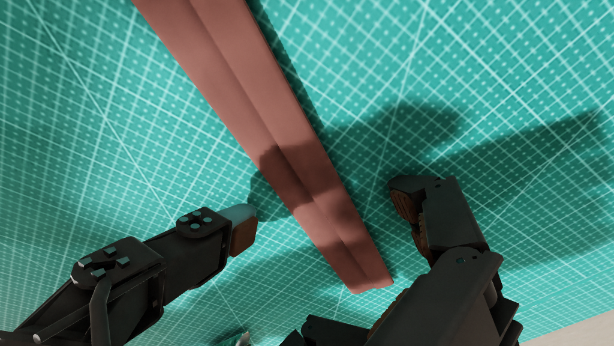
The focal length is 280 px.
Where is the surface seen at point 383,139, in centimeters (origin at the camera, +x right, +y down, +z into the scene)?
(3.8, -1.7, 13.8)

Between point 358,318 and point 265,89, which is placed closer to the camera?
point 265,89

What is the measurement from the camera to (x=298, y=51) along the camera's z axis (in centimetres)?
11.4

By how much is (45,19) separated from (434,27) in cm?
15.1

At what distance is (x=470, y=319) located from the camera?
0.224 feet

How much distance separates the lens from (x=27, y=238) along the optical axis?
0.610 feet

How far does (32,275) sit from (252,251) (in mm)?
174

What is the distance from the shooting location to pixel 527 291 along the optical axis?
0.717 ft

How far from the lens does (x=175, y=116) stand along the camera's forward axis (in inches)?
5.20

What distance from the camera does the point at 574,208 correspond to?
0.17 meters

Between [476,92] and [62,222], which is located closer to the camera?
[476,92]

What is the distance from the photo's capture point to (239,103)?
0.400 feet

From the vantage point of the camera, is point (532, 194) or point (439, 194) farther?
point (532, 194)

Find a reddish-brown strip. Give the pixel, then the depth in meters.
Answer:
(228,41), 0.104 meters

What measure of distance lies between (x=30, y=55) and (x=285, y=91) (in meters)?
0.11

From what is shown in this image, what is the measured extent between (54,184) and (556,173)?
0.28 meters

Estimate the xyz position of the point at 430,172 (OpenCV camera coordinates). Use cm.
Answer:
(6.7, 0.0, 15.0)

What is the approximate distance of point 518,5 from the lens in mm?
104
